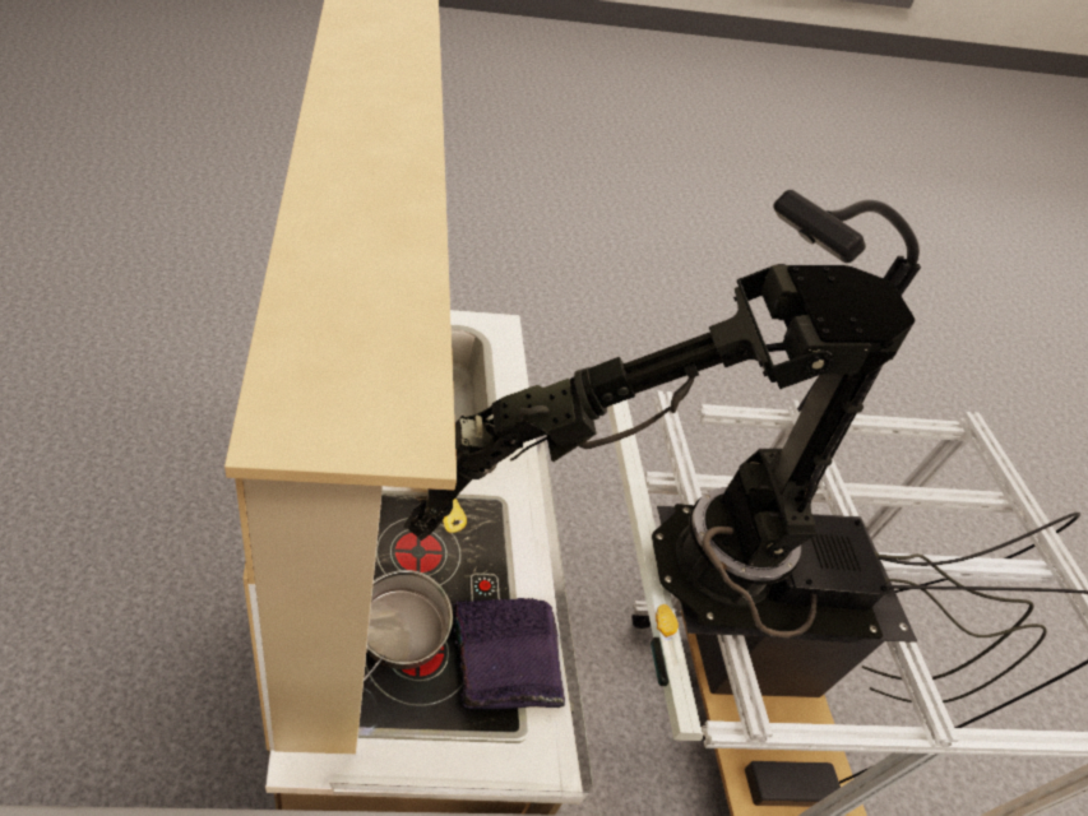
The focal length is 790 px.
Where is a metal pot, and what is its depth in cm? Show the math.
Location: (415, 607)
Edges: (406, 669), (415, 571)
Span in the image = √((415 − 406)² + (669 − 571)²) = 98 px
Real span ≈ 9.7 cm
Depth = focal length × real span / span in the image = 790 × 9.7 / 98 = 78.2 cm
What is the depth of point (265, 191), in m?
2.415
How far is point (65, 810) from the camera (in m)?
0.448
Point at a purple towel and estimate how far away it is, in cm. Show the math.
Location: (496, 645)
Edges: (504, 599), (512, 708)
Span in the image = √((512 − 504)² + (708 − 599)²) = 109 px
Real span ≈ 10.9 cm
Depth = focal length × real span / span in the image = 790 × 10.9 / 109 = 79.0 cm
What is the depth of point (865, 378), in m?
0.633
